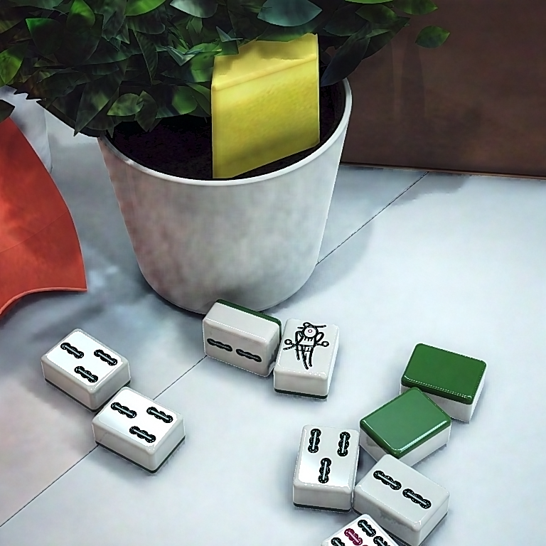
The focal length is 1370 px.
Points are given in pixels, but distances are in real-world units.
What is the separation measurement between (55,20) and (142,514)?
279 mm

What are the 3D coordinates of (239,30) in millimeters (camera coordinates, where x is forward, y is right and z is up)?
(759, -19, 135)

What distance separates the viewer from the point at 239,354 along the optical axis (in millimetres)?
833

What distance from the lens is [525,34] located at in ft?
2.88

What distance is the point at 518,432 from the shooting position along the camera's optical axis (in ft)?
2.65

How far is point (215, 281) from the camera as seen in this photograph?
0.84m

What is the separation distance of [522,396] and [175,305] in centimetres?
22.7

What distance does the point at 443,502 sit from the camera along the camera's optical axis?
2.456ft

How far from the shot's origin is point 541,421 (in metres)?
0.81

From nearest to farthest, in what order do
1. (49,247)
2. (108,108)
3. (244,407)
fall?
(108,108) < (244,407) < (49,247)

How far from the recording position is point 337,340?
2.748 feet

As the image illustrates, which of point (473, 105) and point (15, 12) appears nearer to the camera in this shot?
point (15, 12)

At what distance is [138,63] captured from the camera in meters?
0.76

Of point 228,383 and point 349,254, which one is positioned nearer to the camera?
point 228,383

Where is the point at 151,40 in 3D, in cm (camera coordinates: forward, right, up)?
(75.4, -6.7, 12.8)

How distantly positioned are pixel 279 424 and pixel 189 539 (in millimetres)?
94

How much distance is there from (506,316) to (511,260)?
0.05 m

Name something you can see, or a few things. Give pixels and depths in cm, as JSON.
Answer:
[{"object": "bird mahjong tile", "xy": [300, 348], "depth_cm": 82.6}]
